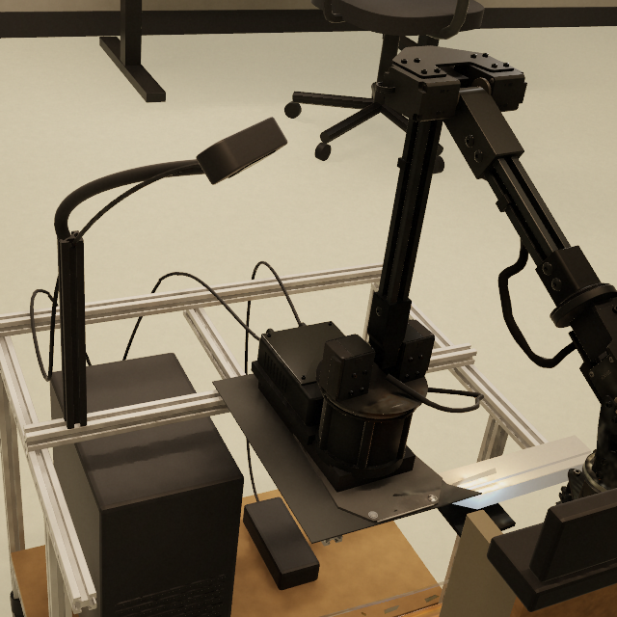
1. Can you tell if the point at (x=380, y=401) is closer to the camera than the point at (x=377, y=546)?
yep
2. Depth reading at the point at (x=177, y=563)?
104.3 centimetres
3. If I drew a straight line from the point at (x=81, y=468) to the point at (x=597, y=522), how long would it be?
76.3 centimetres
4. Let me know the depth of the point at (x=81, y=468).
101.9 centimetres
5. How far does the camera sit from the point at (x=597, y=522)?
35.0 centimetres
